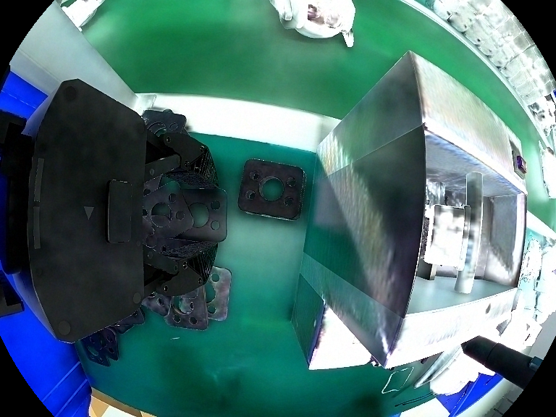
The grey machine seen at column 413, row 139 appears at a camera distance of 66 mm.
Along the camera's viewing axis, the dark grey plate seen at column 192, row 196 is 193 mm out.
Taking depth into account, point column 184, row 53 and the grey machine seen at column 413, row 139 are 281 mm apart.
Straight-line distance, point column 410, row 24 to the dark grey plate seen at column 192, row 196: 521 mm.
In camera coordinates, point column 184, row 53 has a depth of 203 mm.
